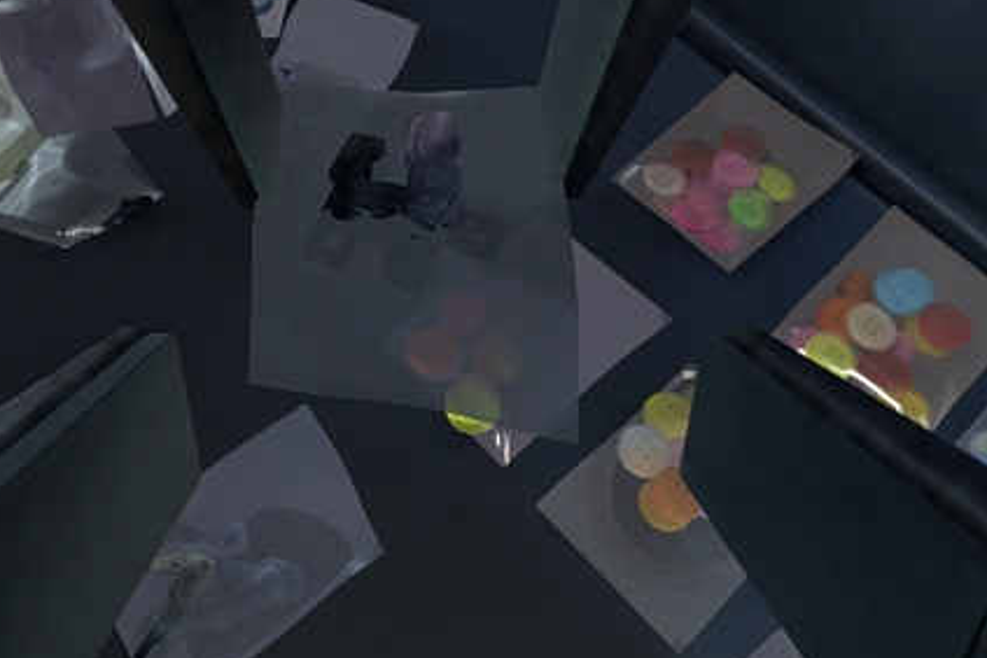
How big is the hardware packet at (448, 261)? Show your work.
True size ≈ 5.1 cm
Endpoints: (252, 256), (573, 265)
Size in pixels = √((573 − 252)² + (265 − 256)²) = 321 px
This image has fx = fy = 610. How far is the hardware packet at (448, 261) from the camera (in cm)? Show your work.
Distance from the camera = focal length × true size / size in pixels = 610 × 5.1 / 321 = 9.7 cm
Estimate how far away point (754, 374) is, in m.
0.06
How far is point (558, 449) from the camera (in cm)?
17.1
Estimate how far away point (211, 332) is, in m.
0.18
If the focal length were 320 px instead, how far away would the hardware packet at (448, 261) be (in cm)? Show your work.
Distance from the camera = focal length × true size / size in pixels = 320 × 5.1 / 321 = 5.1 cm
